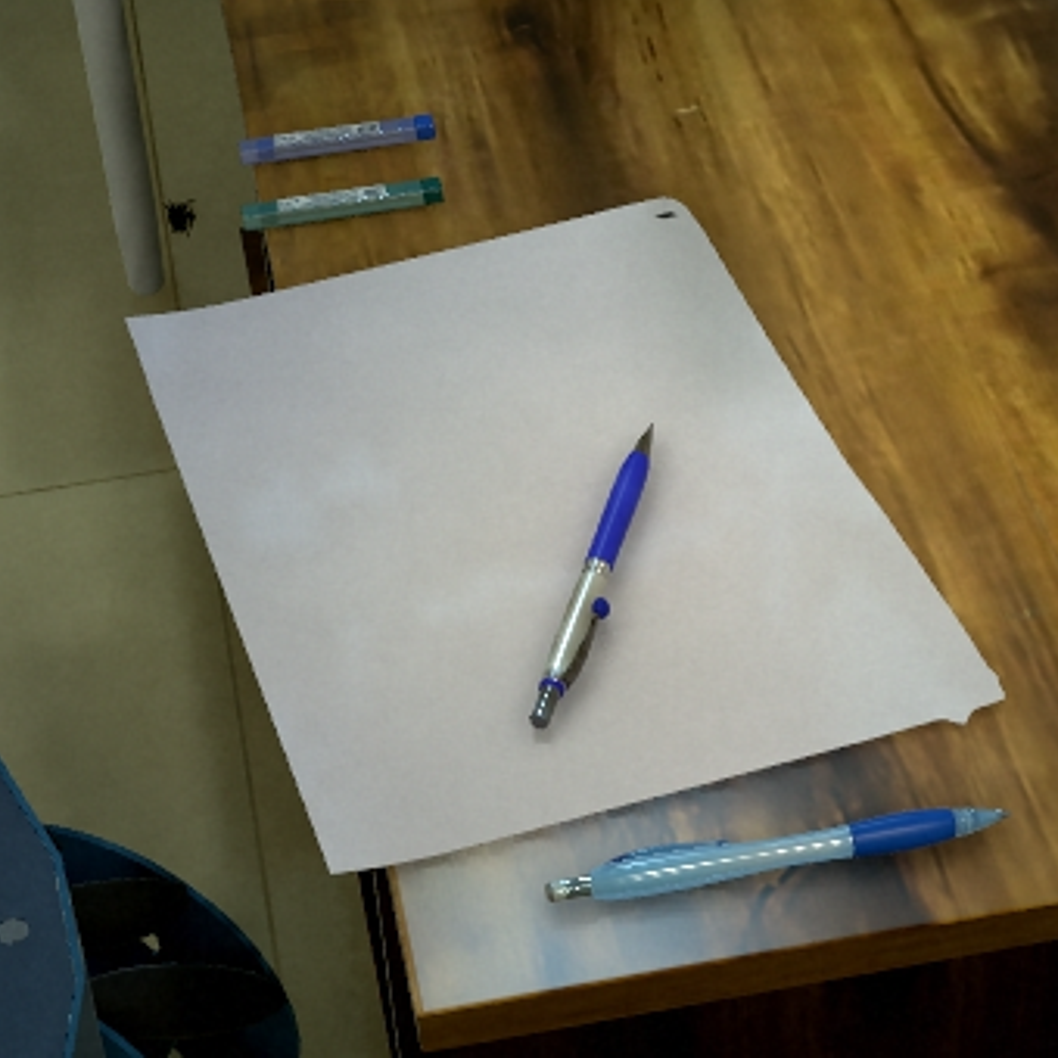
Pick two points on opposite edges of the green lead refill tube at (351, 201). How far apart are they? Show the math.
Physical span: about 6.8 cm
Edge pixels: (243, 217), (422, 192)
Span in pixels = sqrt((422 - 243)^2 + (217 - 192)^2) = 181 px
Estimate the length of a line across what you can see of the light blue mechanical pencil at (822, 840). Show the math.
Physical span: about 10.8 cm
Edge pixels: (591, 881), (955, 818)
Span in pixels = sqrt((955 - 591)^2 + (881 - 818)^2) = 369 px
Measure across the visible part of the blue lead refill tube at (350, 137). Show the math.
Physical span: about 6.9 cm
Edge pixels: (240, 153), (416, 128)
Span in pixels = sqrt((416 - 240)^2 + (153 - 128)^2) = 178 px
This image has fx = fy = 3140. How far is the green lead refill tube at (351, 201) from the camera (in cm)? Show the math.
Depth = focal length * physical span / span in pixels = 3140 * 6.8 / 181 = 118.0 cm
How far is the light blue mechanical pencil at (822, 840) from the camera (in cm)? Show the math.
Depth = focal length * physical span / span in pixels = 3140 * 10.8 / 369 = 91.9 cm
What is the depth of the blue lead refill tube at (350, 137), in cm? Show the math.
Depth = focal length * physical span / span in pixels = 3140 * 6.9 / 178 = 121.7 cm
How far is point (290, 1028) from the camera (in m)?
1.32
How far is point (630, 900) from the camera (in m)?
0.91
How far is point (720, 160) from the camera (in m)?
1.21
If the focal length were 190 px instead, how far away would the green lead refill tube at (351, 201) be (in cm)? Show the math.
Depth = focal length * physical span / span in pixels = 190 * 6.8 / 181 = 7.1 cm
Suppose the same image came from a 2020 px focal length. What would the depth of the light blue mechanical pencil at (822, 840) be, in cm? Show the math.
Depth = focal length * physical span / span in pixels = 2020 * 10.8 / 369 = 59.1 cm
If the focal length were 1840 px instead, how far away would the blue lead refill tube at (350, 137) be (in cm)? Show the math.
Depth = focal length * physical span / span in pixels = 1840 * 6.9 / 178 = 71.3 cm
